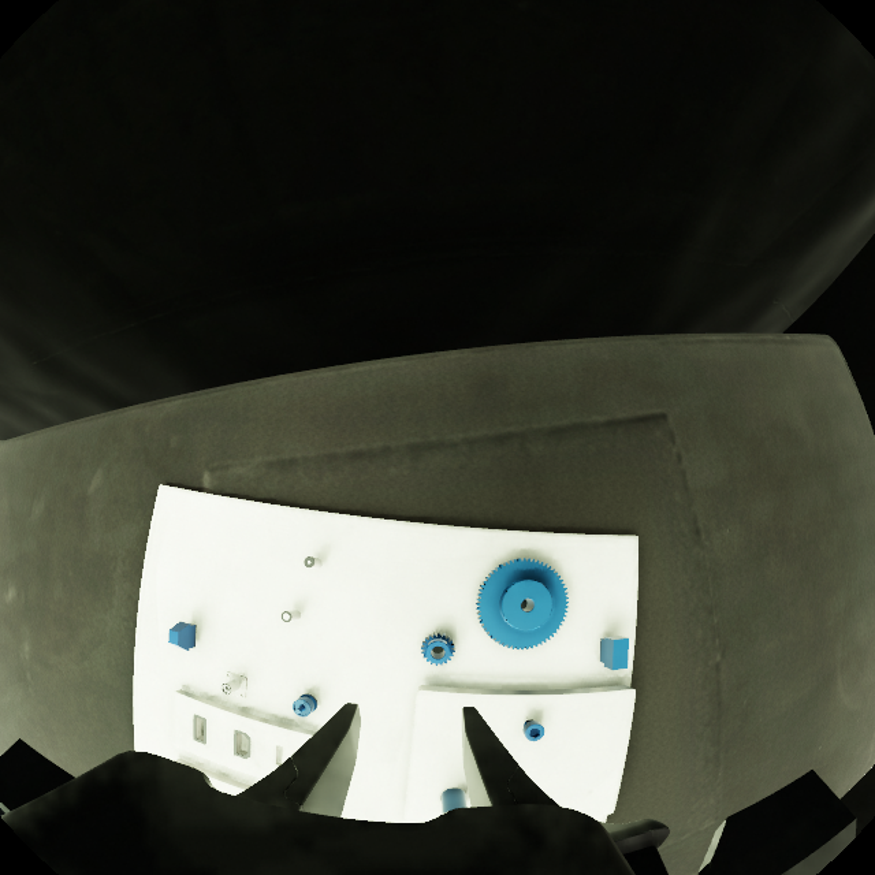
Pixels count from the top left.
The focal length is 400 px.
> gripper pushed 7.4 cm where it points... still short of point (81,490)?
yes
> Is the gripper to the left of point (777,479) in the image?
yes
> Are the gripper fingertips closer than 10 cm to point (164,469)?
no
> What's the left-right and up-down distance between where the gripper is pointing and point (81,490)?
left by 34.1 cm and up by 2.3 cm
